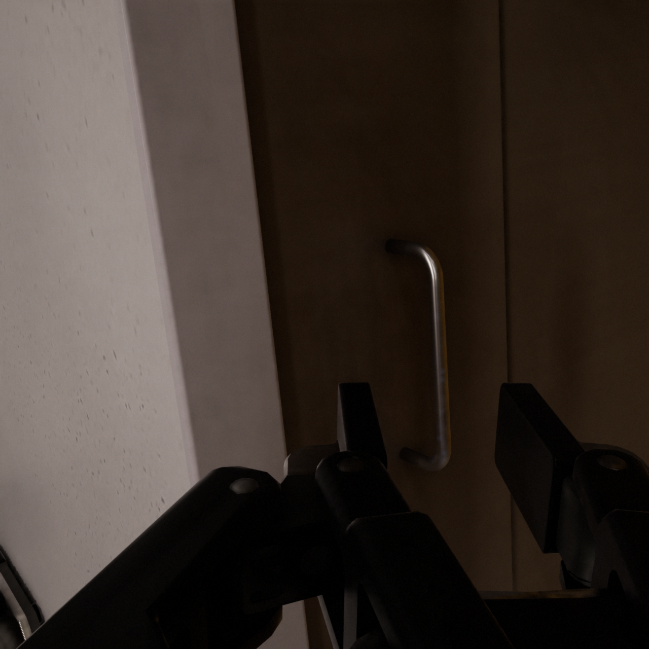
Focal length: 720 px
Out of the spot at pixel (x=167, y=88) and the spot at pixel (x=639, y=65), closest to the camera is the spot at pixel (x=167, y=88).
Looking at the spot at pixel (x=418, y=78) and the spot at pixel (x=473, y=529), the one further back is the spot at pixel (x=473, y=529).
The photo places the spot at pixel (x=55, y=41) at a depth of 246 mm.
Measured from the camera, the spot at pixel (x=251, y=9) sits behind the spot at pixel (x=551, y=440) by 119 mm.
